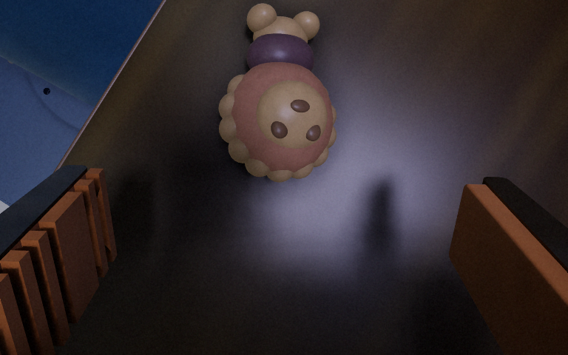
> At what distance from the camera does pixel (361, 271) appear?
0.117 metres
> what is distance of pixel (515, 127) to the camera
0.118 metres
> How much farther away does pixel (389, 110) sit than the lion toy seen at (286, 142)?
0.020 metres
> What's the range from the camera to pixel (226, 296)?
0.116 metres
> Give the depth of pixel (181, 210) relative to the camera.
0.117 metres
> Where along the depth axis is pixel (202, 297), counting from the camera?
0.116 metres
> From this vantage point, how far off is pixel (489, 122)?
0.118 metres
